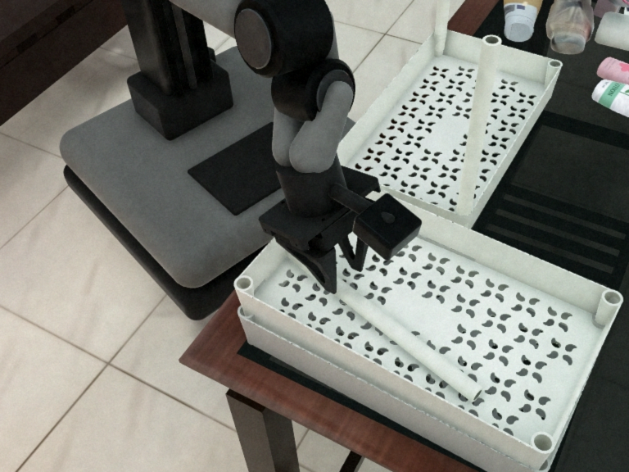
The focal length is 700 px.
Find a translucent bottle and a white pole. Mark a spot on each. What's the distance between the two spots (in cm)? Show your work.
Translucent bottle: at (576, 8), depth ≈ 106.5 cm
White pole: at (373, 310), depth ≈ 68.9 cm
Gap across the image ≈ 53.8 cm
Depth gap = 106.5 − 68.9 = 37.6 cm
Distance = √(gap across the image² + depth gap²) = √(53.8² + 37.6²) = 65.6 cm
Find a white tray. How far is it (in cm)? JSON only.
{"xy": [327, 370], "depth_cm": 68.4}
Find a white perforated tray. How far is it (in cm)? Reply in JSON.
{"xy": [351, 152], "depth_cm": 90.5}
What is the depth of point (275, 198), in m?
1.233
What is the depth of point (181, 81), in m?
1.293
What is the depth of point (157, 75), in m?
1.278
